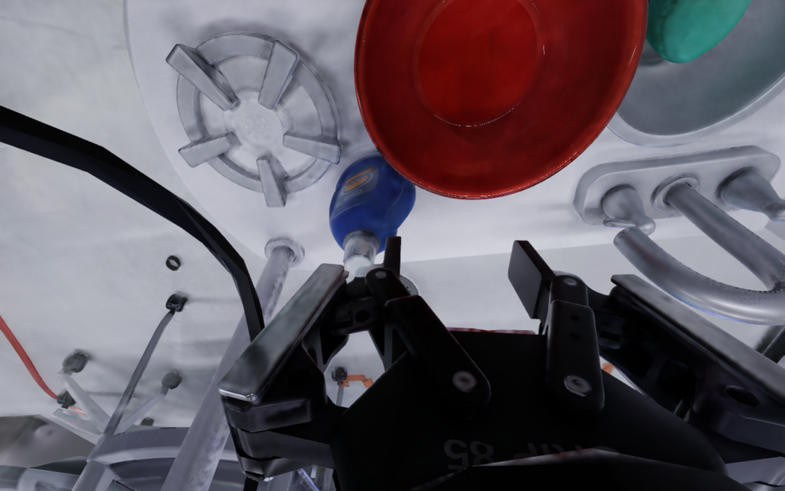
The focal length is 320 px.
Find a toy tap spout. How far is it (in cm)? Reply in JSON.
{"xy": [769, 258], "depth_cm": 21.1}
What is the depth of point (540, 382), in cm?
8.2
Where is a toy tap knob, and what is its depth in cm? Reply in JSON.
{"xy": [742, 188], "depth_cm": 27.0}
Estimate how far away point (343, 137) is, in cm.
28.7
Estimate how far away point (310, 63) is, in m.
0.25
